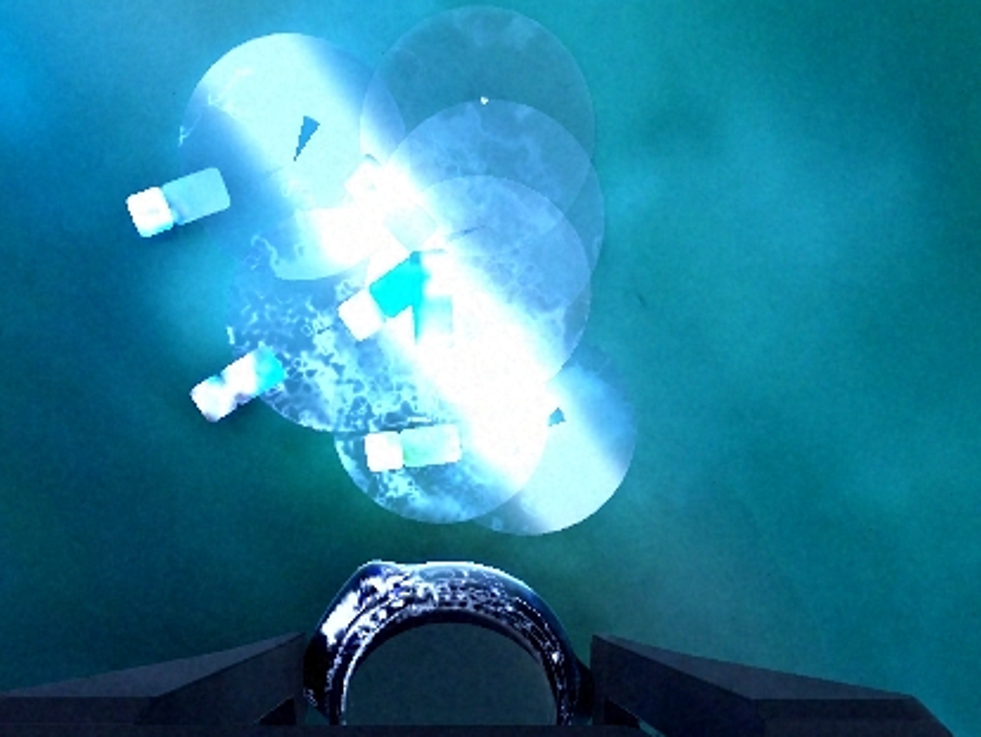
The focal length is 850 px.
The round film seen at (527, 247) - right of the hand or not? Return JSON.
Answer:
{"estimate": true}
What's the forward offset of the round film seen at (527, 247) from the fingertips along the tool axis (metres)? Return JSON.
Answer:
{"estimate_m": 0.022}
